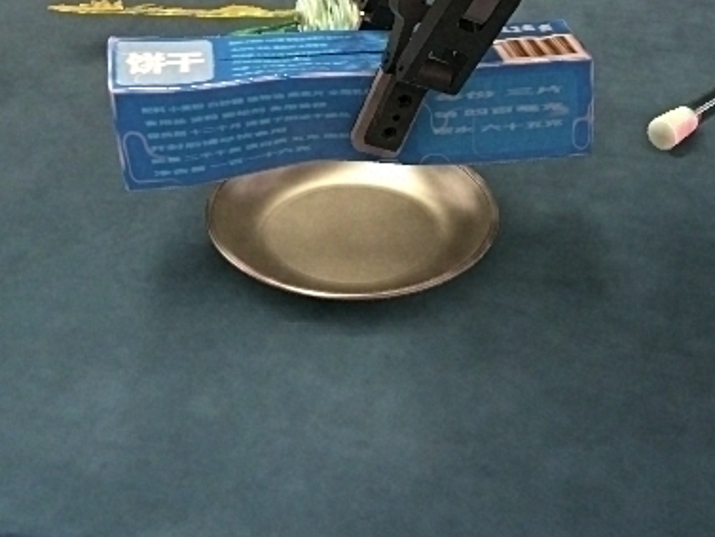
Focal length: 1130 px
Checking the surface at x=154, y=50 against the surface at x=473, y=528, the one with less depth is the surface at x=473, y=528.
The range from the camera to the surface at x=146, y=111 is 45 centimeters.
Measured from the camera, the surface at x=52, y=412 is 44 centimeters away.
